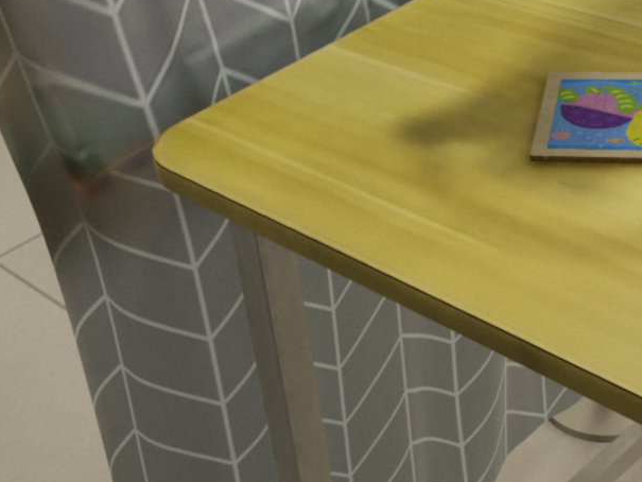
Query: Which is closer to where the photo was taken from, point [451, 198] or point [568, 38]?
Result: Point [451, 198] is closer to the camera.
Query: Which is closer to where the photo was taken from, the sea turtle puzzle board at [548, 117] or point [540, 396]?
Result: The sea turtle puzzle board at [548, 117] is closer to the camera.
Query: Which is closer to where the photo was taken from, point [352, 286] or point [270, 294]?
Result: Point [270, 294] is closer to the camera.
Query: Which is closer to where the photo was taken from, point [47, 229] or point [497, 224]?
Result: Point [497, 224] is closer to the camera.
